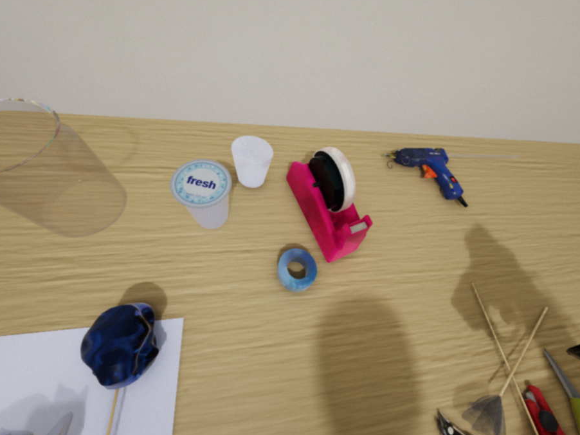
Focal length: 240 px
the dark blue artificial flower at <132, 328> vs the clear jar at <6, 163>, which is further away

That would be the clear jar.

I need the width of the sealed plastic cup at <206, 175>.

About 91 millimeters, judging by the image.

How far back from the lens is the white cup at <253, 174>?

It's 368 millimeters away.

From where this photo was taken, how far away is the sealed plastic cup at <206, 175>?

Its depth is about 300 millimeters.

